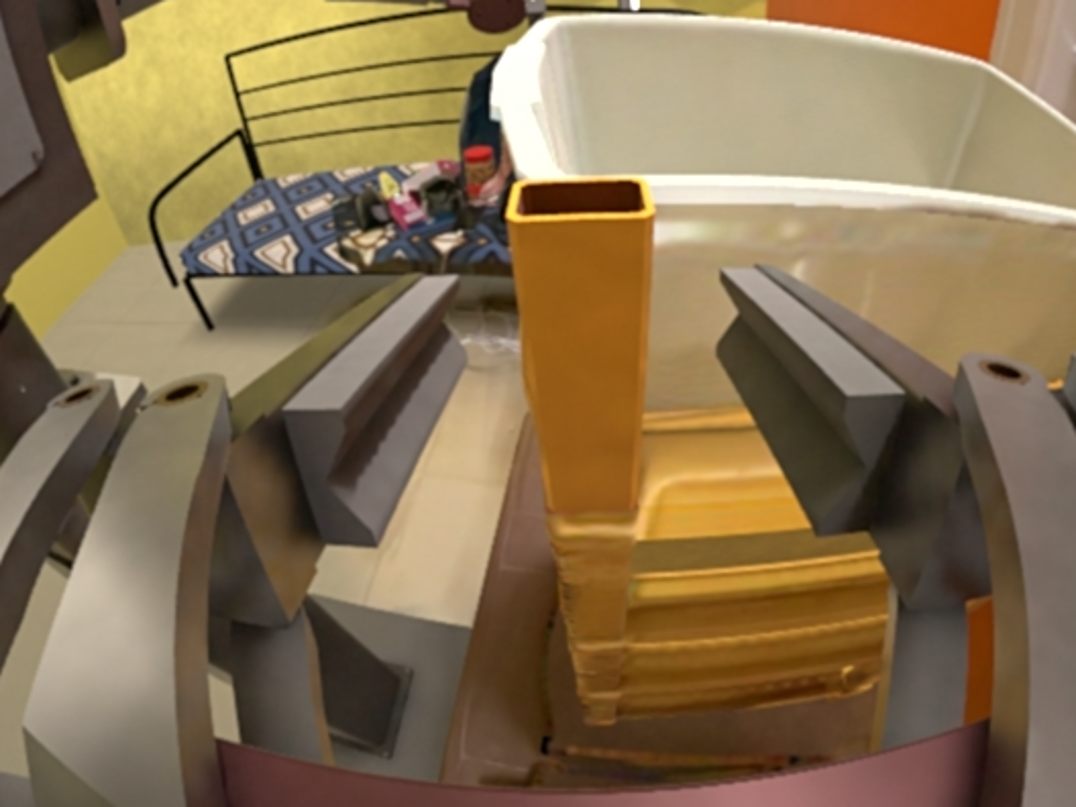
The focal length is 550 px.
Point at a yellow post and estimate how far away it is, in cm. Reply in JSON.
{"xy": [561, 272], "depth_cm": 13.0}
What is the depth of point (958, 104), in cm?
31.8
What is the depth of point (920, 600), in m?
0.05
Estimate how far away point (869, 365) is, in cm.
6.1
